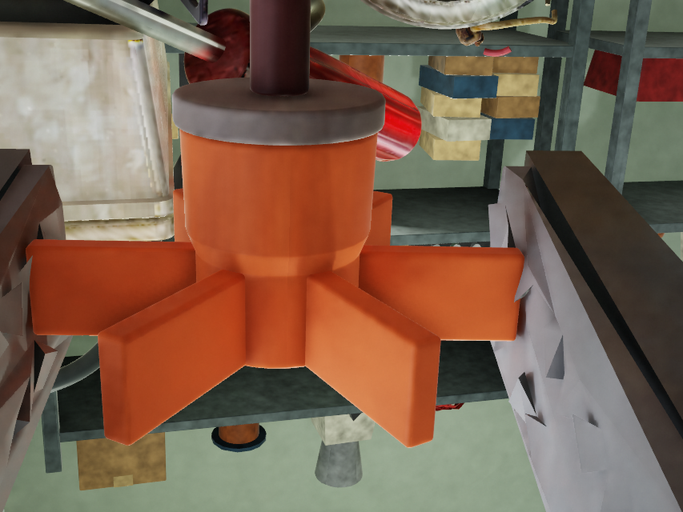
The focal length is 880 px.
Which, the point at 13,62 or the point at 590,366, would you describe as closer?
the point at 590,366

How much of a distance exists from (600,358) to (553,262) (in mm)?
11

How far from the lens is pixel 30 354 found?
0.060 metres

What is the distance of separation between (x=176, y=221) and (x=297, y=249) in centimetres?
2.2

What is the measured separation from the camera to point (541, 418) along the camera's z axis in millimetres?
57

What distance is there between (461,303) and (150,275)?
2.1 cm

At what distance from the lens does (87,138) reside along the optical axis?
213mm

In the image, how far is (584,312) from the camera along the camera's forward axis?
50 mm

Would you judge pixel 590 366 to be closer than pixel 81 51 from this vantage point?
Yes

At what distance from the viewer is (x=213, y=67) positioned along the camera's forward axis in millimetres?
246

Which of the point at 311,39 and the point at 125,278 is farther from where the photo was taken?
the point at 311,39

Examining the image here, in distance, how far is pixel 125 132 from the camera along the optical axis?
215mm

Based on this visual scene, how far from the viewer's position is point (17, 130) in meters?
0.210

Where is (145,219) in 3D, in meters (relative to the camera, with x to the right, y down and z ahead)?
(-0.050, -0.009, 0.222)

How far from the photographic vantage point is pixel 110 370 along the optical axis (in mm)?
46

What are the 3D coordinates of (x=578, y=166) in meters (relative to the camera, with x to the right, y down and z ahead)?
(0.018, -0.007, 0.067)
